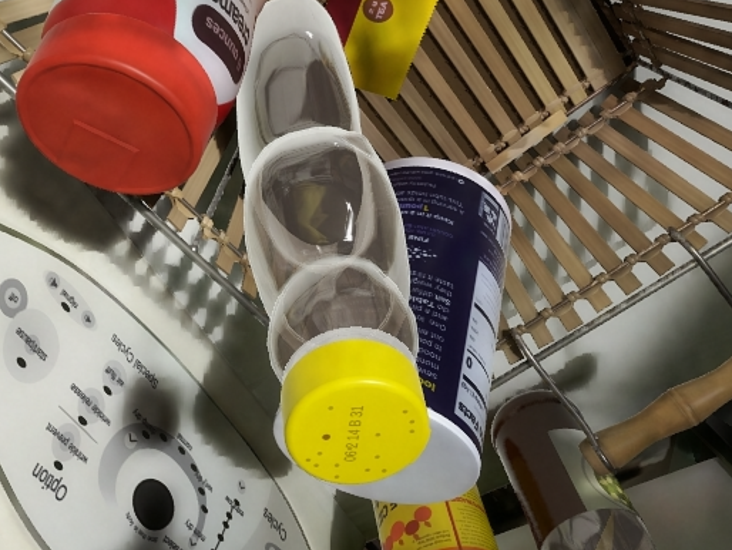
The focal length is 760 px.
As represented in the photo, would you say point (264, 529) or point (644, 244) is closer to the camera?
point (644, 244)

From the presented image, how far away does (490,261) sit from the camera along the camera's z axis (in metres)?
0.343

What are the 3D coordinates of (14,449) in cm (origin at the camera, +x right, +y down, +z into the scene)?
(-16.2, 8.1, 34.0)

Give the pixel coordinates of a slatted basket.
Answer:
(486,47)

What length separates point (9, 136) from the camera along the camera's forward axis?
36.4cm

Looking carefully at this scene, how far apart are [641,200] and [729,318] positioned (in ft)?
0.645

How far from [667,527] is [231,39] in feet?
5.748

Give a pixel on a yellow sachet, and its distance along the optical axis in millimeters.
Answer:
(395, 19), 371 millimeters

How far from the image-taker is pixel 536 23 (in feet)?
1.268

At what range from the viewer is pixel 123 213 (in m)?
0.416

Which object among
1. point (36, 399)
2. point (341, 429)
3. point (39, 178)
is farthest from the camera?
point (39, 178)

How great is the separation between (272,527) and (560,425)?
201 mm

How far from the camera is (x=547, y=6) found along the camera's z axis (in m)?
0.382

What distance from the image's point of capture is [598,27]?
1.289 ft

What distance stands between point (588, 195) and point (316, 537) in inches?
12.29

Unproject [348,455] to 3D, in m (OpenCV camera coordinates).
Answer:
(-0.004, 0.043, 0.181)

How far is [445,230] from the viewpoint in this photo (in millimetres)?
335

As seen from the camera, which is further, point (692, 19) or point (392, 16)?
point (692, 19)

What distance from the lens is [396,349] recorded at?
18.4cm
